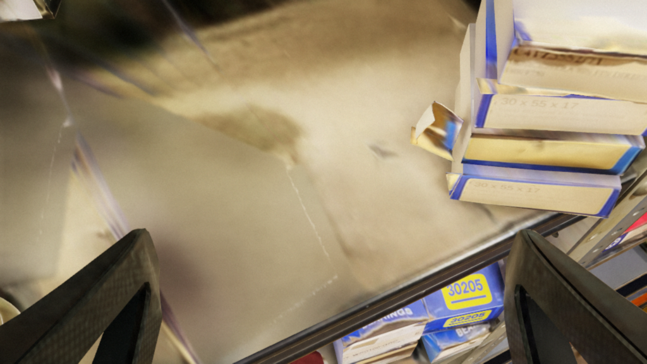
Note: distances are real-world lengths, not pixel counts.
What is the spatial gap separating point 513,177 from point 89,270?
0.549ft

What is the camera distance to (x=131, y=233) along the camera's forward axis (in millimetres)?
107

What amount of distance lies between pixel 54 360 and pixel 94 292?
0.014 metres

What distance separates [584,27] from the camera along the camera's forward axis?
0.528 feet

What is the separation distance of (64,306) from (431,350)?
15.36 inches

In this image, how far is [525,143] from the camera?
0.190m

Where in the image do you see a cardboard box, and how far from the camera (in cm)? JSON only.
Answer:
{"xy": [380, 356], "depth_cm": 40.2}

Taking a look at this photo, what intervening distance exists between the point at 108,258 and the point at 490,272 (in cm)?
35.7

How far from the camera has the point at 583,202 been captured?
0.680 ft

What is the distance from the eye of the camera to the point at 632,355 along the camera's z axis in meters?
0.068

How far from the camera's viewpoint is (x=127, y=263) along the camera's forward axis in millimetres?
96

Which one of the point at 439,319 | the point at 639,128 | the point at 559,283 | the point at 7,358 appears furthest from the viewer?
the point at 439,319

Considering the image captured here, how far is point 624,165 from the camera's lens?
193 millimetres

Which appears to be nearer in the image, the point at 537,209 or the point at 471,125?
the point at 471,125

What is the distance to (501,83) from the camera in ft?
0.563

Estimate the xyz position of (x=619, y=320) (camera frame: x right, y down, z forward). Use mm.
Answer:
(47, 22, 76)

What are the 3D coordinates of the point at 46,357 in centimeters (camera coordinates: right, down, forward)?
(-4.1, 2.6, 7.0)

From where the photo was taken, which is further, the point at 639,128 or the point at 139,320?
the point at 639,128

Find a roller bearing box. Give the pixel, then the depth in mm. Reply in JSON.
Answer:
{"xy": [503, 147], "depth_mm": 193}
